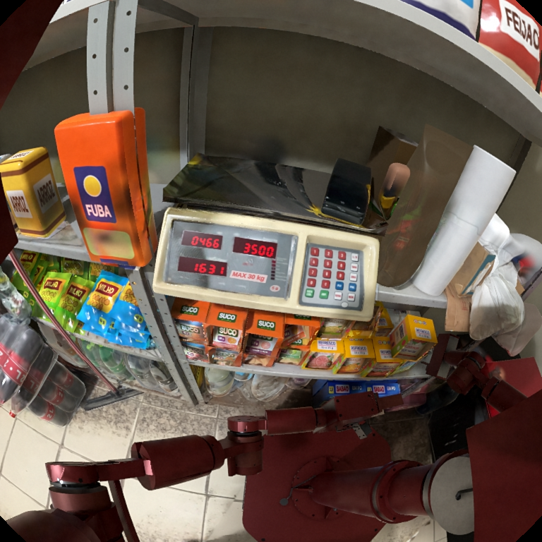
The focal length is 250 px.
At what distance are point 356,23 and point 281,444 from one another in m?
1.151

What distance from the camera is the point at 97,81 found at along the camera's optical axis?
0.193 meters

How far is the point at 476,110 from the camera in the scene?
39.5cm

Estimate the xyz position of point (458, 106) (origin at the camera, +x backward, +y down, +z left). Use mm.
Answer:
(-404, -408, -464)

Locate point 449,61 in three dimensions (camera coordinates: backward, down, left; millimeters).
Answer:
(-253, -374, -317)

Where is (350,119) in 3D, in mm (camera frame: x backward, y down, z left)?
(-488, -349, -183)

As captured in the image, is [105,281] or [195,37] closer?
[195,37]

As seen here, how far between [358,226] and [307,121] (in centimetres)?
30.4

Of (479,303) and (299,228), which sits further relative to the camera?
(479,303)

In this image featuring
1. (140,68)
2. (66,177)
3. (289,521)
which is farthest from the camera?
(289,521)

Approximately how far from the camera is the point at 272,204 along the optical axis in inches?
15.49

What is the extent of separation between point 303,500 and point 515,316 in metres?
0.831

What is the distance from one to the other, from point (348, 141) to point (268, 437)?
0.960 metres

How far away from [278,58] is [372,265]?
46.7 cm

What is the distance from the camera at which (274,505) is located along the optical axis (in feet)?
1.914

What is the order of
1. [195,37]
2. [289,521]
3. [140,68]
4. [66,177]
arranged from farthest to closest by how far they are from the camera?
[289,521], [140,68], [195,37], [66,177]

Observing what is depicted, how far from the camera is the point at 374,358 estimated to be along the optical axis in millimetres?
650

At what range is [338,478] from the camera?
1.642 feet

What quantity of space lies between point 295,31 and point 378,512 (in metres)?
0.946

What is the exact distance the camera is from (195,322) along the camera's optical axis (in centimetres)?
56.1

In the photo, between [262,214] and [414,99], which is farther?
[414,99]

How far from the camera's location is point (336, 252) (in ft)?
1.246

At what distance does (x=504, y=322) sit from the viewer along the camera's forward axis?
35.1 centimetres
